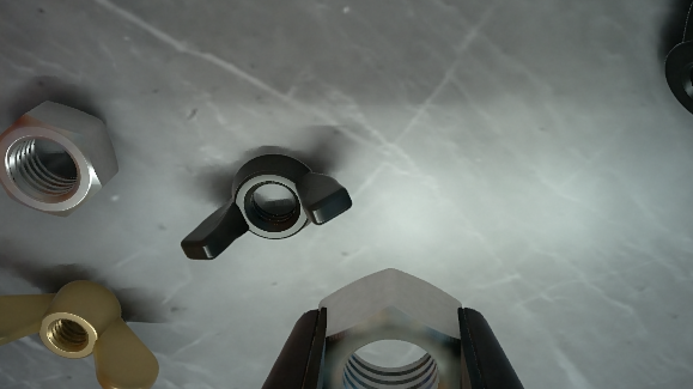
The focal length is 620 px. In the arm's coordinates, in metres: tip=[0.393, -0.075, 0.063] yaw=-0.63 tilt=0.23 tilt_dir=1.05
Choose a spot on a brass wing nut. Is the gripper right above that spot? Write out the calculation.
Brass wing nut: at (55, 317)
Spot straight below the gripper: (395, 186)
Offset right in the picture ≈ -0.085 m
Offset up in the picture ≈ -0.033 m
Picture right, in the arm's axes = (cos(yaw), sin(yaw)) = (cos(-0.63), sin(-0.63)) = (0.808, -0.589)
Picture up, in the arm's axes = (-sin(yaw), cos(yaw)) = (0.589, 0.808)
Move = offset right · picture right + offset up · picture up = -0.085 · (0.808, -0.589) + (-0.033) · (0.589, 0.808) = (-0.088, 0.023) m
New position = tip + move = (0.393, -0.075) + (-0.088, 0.023) = (0.305, -0.052) m
Distance to move = √((-0.088)² + 0.023²) = 0.091 m
Lined up (within 0.02 m)? 0.091 ≥ 0.02, so no
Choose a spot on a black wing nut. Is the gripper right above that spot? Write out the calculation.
Black wing nut: at (685, 68)
Spot straight below the gripper: (395, 186)
Offset right in the picture ≈ 0.062 m
Offset up in the picture ≈ 0.034 m
Picture right, in the arm's axes = (cos(yaw), sin(yaw)) = (cos(-0.63), sin(-0.63)) = (0.808, -0.589)
Picture up, in the arm's axes = (-sin(yaw), cos(yaw)) = (0.589, 0.808)
Move = offset right · picture right + offset up · picture up = 0.062 · (0.808, -0.589) + 0.034 · (0.589, 0.808) = (0.070, -0.009) m
New position = tip + move = (0.393, -0.075) + (0.070, -0.009) = (0.463, -0.084) m
Distance to move = √(0.070² + (-0.009)²) = 0.071 m
Lined up (within 0.02 m)? 0.071 ≥ 0.02, so no
